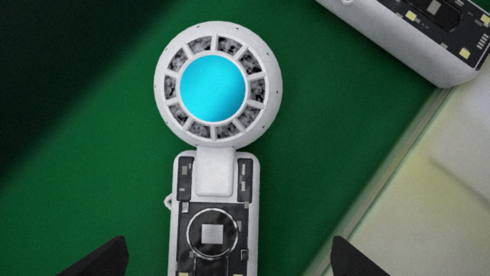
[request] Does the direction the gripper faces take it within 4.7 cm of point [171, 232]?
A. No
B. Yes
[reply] B
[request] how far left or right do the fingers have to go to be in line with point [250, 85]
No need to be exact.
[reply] Right: 1 cm
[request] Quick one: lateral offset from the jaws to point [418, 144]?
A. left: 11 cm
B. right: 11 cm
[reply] B
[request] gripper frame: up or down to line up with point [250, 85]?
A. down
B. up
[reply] B
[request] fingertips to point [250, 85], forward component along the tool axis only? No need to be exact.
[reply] 3 cm
